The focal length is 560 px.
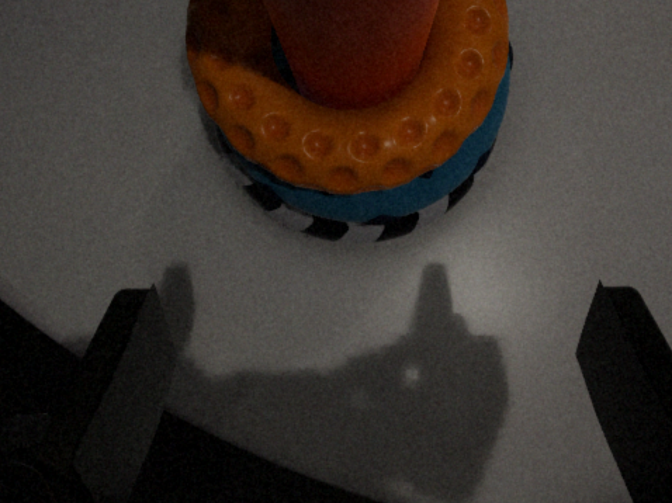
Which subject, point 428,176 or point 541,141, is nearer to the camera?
point 428,176

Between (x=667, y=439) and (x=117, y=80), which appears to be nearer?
(x=667, y=439)

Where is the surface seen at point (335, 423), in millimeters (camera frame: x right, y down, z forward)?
(0, 65, 214)

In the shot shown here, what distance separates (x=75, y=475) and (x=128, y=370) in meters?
0.019

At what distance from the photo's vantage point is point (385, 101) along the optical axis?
147 mm

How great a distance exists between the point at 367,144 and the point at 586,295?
120mm

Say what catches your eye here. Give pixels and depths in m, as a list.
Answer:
- yellow orange ring (457, 85): 0.140 m

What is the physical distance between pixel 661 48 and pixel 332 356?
7.01 inches

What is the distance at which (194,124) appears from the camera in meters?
0.221

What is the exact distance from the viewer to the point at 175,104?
0.221 meters

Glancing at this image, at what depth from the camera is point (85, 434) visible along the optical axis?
0.084 metres

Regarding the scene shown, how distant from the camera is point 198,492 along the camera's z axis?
1.284m

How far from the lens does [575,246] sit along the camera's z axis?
0.694 ft

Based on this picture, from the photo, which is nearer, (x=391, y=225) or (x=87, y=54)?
(x=391, y=225)

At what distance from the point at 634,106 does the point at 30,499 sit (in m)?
0.227

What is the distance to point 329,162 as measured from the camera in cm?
14.3

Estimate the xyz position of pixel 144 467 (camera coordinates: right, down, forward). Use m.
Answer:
(-0.427, 0.481, 1.292)

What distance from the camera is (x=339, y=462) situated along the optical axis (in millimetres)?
214
